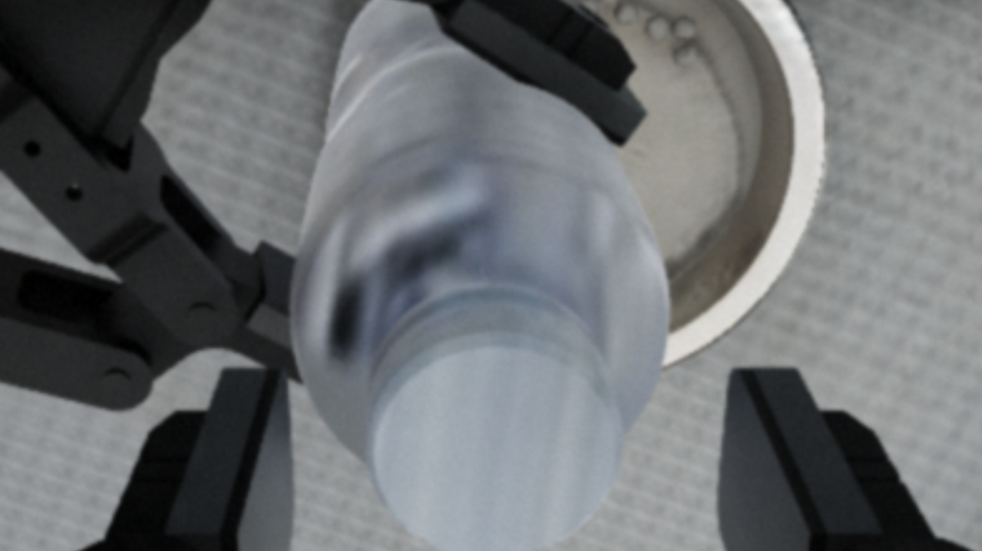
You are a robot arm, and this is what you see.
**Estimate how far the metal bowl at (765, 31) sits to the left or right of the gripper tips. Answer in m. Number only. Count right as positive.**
0.076

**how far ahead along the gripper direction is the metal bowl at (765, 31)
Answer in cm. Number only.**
23.4

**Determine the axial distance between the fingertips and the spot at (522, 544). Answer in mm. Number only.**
7

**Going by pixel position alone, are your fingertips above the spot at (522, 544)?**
yes

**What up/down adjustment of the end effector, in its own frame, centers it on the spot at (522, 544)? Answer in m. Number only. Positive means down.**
0.017

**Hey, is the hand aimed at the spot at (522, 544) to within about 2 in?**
yes

